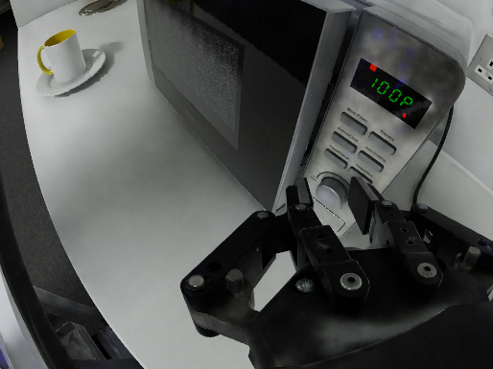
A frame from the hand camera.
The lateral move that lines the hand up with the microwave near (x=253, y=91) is 52 millimeters left.
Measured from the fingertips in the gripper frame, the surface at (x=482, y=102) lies 327 millimeters right, 58 millimeters up and 197 millimeters forward.
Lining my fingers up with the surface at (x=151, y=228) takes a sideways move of 187 millimeters left.
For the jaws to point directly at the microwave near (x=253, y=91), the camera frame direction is up.
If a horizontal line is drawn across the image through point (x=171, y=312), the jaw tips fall above it.
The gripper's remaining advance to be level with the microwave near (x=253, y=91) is 59 millimeters.
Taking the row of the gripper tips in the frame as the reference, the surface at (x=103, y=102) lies above it.
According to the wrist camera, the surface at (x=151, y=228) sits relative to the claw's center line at 96 millimeters down.
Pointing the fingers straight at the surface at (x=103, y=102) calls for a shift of 362 millimeters left and 48 millimeters up.
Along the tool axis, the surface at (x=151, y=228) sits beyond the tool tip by 86 millimeters.
